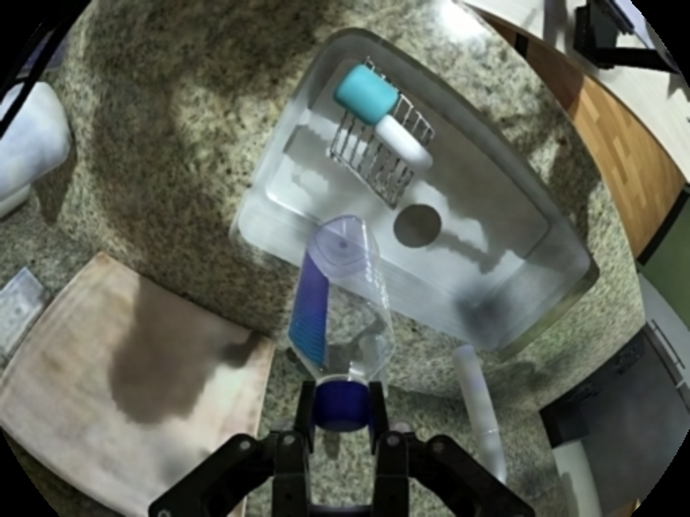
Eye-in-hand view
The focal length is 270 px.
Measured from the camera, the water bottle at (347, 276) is 16.6 centimeters away.
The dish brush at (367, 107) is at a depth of 23.1 centimeters.
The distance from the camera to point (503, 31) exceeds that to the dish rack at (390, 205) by 35.6 centimeters.
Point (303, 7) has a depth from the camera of 17.9 centimeters.
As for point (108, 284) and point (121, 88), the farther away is point (108, 284).
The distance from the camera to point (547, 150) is 25.4 centimeters.
